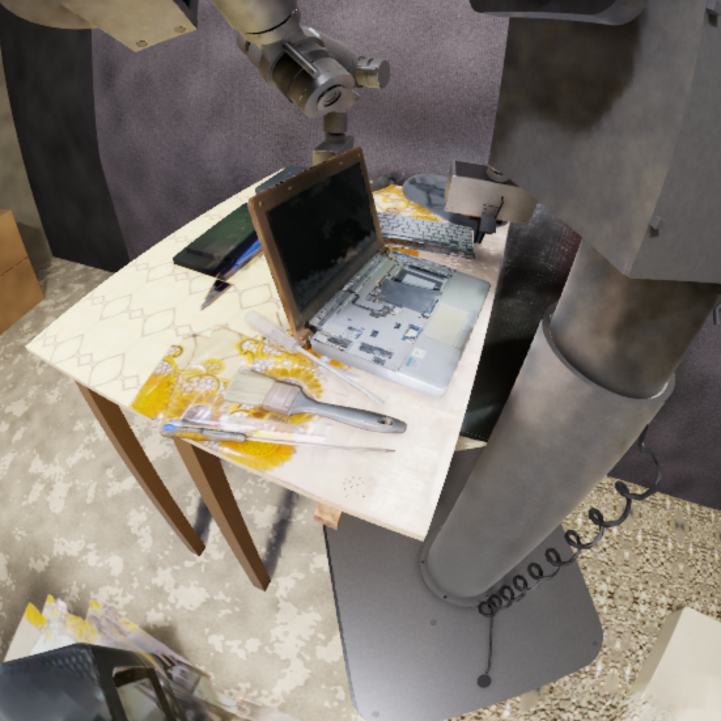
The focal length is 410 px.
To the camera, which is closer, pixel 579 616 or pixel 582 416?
pixel 582 416

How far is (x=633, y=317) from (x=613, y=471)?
1.453m

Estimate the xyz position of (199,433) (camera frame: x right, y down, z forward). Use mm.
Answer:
(-164, 75, 396)

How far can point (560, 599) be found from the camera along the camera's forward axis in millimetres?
707

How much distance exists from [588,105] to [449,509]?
2.770 ft

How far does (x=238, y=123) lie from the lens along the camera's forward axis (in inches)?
41.33

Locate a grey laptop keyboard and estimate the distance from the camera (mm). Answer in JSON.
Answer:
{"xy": [418, 233], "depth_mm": 731}

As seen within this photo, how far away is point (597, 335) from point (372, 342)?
26.9 cm

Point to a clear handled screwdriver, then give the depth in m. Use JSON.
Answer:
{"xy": [255, 318], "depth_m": 0.521}

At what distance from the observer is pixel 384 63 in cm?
53.5

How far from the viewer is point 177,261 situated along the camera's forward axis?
640 millimetres

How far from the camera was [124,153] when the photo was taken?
1235 mm

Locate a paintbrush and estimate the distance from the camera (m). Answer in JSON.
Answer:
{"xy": [268, 393], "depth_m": 0.442}

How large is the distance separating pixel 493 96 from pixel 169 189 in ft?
3.665

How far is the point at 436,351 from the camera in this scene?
0.492 m

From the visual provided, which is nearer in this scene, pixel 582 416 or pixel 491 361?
pixel 582 416

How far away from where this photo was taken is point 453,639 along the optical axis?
65.7 cm

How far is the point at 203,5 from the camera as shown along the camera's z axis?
83.9cm

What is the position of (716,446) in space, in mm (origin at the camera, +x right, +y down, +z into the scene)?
(1303, 306, 1094)

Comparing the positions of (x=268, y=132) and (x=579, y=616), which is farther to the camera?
(x=268, y=132)
